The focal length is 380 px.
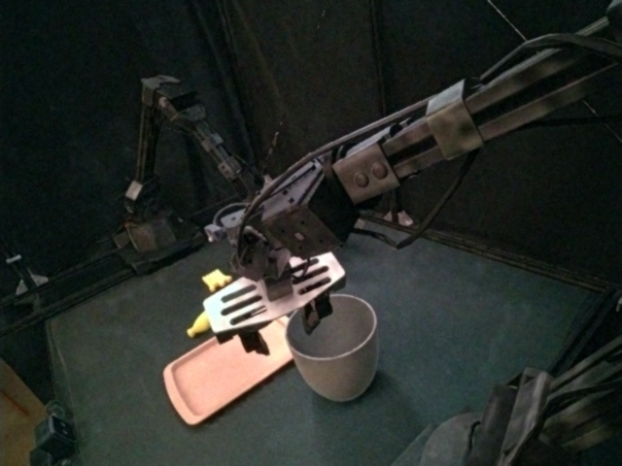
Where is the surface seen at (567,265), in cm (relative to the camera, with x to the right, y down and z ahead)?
(44.5, 5.7, 65.4)

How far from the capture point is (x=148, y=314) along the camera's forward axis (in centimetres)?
80.1

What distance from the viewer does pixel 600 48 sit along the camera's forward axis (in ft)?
0.377

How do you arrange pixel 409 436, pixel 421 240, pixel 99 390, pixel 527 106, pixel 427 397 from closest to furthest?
pixel 527 106, pixel 409 436, pixel 427 397, pixel 99 390, pixel 421 240

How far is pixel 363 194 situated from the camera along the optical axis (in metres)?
0.211

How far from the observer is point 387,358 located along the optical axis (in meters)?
0.568

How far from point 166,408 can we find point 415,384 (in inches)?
14.61

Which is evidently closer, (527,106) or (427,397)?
(527,106)

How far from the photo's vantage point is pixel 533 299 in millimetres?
613

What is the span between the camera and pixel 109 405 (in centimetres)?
60.0

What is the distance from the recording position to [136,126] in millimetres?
1131

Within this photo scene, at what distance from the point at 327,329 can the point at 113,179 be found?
2.986 feet

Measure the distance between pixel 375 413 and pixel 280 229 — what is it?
36.8cm

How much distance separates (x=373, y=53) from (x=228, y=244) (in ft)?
1.914

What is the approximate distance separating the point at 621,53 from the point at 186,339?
0.721 m

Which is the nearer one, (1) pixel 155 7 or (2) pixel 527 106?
(2) pixel 527 106

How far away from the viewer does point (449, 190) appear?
0.189m

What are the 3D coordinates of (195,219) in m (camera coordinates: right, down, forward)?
(-0.369, -0.042, 1.207)

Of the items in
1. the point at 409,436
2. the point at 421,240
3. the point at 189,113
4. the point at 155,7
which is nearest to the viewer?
the point at 409,436

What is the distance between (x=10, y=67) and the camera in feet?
3.044

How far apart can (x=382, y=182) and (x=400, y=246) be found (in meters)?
0.040

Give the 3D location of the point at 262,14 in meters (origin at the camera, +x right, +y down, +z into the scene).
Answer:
(-0.125, -0.570, 0.979)

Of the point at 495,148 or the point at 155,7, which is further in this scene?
the point at 155,7
